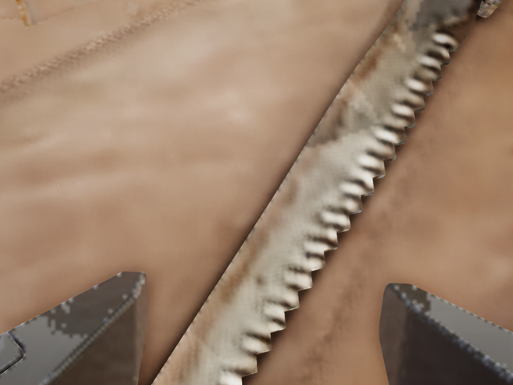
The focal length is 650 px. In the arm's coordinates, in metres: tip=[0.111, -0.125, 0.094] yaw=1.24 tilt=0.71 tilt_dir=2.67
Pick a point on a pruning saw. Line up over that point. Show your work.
Pruning saw: at (319, 207)
Spot straight below the gripper: (241, 332)
Offset right in the image ≈ 0.016 m
Offset up in the image ≈ 0.029 m
Image right, in the arm's axes = (cos(yaw), sin(yaw)) = (cos(1.24), sin(1.24)) = (0.325, 0.946)
Image up, in the arm's axes = (-sin(yaw), cos(yaw)) = (-0.946, 0.325)
Move = offset right × image right + offset up × image up = 0.016 × (0.325, 0.946) + 0.029 × (-0.946, 0.325) = (-0.022, 0.025) m
New position = tip + move = (0.111, -0.125) + (-0.022, 0.025) = (0.089, -0.100) m
Length of the move = √((-0.022)² + 0.025²) = 0.033 m
Lined up already (within 0.02 m)? 0.033 ≥ 0.02, so no
